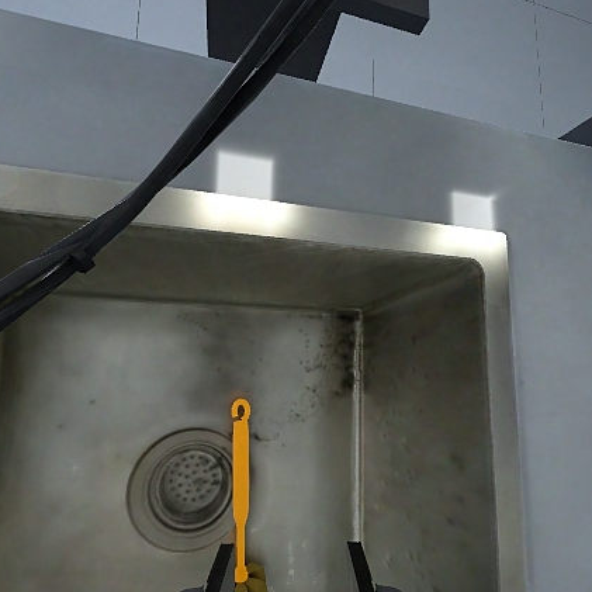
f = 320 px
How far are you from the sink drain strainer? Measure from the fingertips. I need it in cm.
21.0cm
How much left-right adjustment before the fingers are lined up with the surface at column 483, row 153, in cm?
right: 13.3cm
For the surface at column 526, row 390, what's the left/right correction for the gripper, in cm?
right: 15.3cm
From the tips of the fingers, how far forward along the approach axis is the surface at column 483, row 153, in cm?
4.7cm
